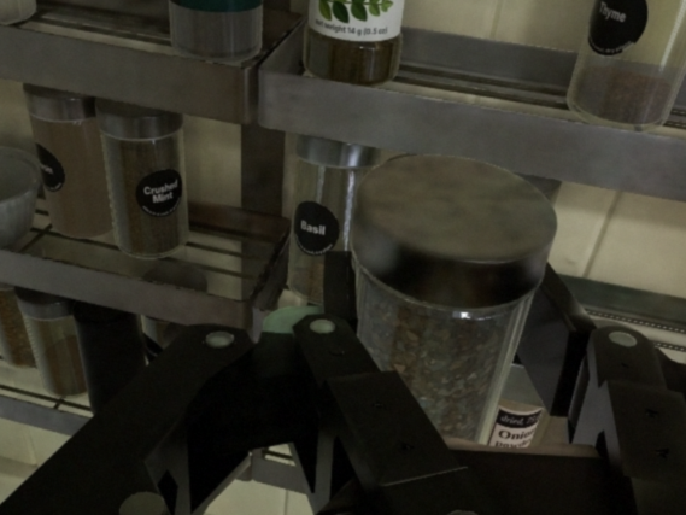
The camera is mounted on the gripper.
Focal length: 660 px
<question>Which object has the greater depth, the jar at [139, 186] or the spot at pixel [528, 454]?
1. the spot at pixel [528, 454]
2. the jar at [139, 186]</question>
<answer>2</answer>
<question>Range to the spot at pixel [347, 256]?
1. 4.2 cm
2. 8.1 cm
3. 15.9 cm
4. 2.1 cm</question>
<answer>3</answer>
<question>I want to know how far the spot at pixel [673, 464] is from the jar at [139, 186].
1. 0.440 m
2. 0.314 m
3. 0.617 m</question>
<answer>2</answer>
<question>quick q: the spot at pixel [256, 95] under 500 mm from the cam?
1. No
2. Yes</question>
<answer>2</answer>
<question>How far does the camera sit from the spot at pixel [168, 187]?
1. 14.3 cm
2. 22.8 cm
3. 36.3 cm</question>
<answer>3</answer>
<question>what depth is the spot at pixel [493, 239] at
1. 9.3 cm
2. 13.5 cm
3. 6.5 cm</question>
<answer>2</answer>
